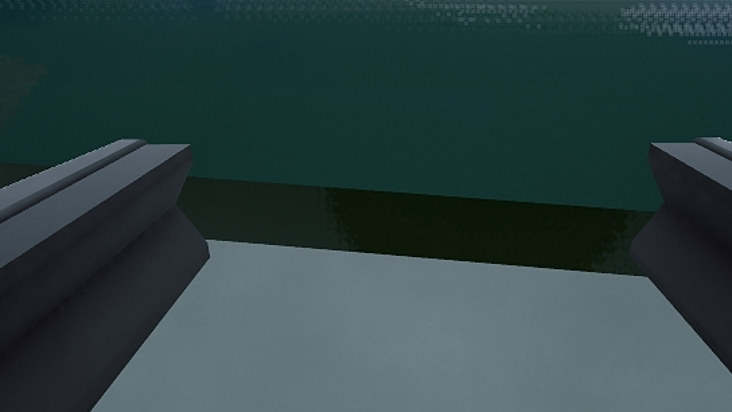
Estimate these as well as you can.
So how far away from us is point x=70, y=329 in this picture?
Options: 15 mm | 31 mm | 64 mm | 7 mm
64 mm
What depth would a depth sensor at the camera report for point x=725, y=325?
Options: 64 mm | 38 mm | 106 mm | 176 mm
64 mm
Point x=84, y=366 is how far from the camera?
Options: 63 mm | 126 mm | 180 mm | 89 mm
63 mm
